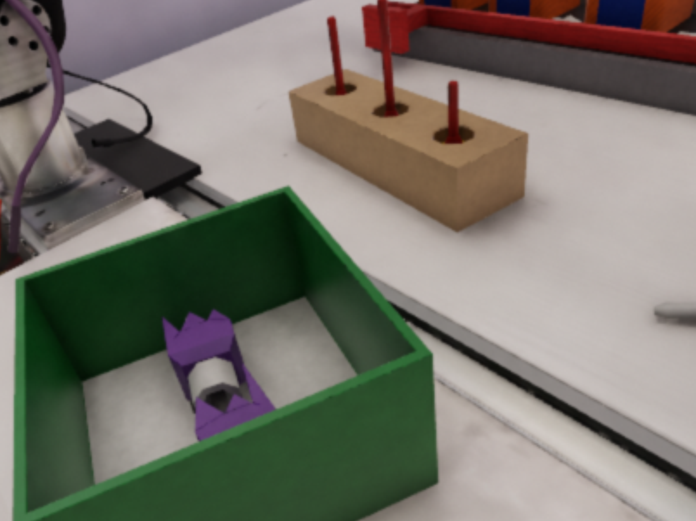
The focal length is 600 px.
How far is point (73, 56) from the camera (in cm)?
75.6
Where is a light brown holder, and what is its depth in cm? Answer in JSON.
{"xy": [376, 151], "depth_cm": 40.3}
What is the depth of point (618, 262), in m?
0.320
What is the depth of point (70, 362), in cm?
29.2
